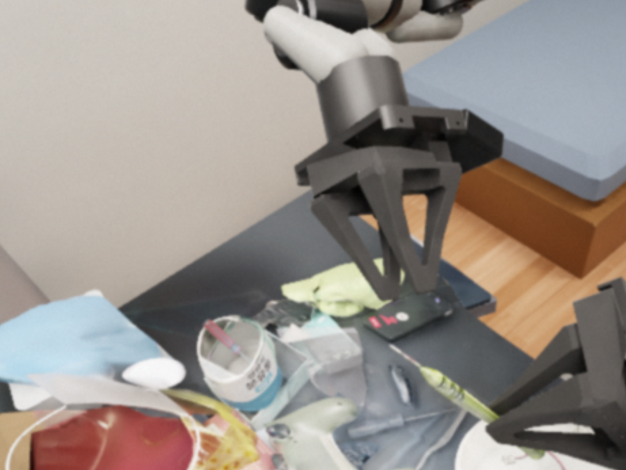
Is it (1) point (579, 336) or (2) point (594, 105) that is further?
(2) point (594, 105)

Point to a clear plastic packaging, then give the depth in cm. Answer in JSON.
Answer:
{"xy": [333, 374], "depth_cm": 71.6}

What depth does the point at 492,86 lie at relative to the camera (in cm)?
177.5

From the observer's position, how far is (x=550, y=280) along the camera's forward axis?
1.69m

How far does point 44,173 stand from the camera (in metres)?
1.44

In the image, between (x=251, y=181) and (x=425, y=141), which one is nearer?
(x=425, y=141)

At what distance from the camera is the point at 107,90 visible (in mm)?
1426

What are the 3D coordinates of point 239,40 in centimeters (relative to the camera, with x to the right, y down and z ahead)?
(-22.6, -60.1, 157.8)

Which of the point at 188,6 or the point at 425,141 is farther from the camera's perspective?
the point at 188,6

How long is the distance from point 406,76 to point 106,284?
131.6cm

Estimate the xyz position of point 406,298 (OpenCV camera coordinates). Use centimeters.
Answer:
(14.8, 10.0, 82.2)

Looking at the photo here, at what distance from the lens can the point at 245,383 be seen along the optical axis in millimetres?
655

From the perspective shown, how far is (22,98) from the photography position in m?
1.31

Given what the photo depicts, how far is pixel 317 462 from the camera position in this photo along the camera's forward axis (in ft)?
2.05

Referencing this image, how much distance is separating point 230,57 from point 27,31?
56.2 centimetres

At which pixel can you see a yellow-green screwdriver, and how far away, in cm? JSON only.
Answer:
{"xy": [465, 400], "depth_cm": 30.3}

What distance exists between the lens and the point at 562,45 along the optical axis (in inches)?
73.69

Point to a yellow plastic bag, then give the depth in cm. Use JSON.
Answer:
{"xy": [232, 450], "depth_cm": 57.8}

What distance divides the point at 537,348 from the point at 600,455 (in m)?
1.37

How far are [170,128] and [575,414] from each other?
151.7 centimetres

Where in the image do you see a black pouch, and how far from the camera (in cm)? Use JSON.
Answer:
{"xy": [276, 314], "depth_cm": 82.4}
